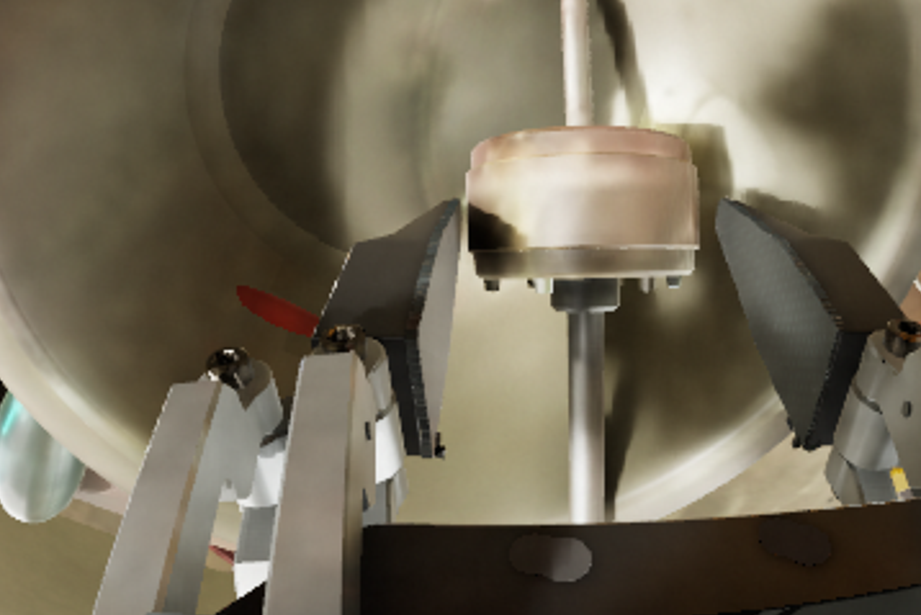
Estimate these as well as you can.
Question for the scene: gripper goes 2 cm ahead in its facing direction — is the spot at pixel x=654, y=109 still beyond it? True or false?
True
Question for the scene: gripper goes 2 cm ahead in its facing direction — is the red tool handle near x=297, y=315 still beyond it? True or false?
False
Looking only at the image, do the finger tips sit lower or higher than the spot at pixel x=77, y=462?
Higher
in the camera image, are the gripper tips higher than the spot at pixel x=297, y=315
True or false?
True
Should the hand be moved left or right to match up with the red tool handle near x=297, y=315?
Left
